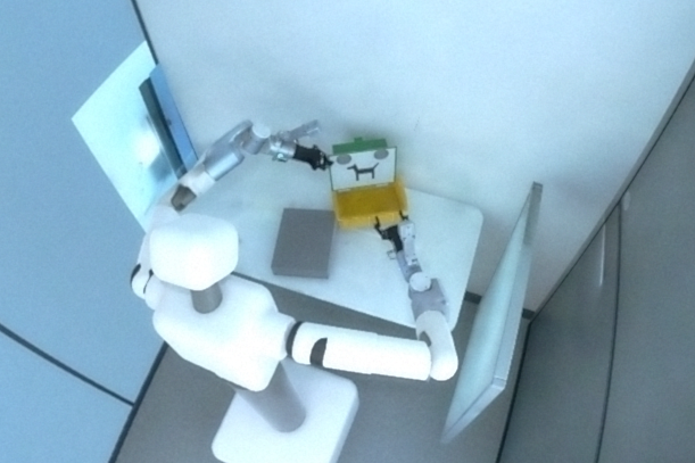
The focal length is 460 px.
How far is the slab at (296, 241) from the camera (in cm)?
158.6
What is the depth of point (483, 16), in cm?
103.1
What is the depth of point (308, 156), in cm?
137.5
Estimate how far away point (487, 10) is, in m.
1.013
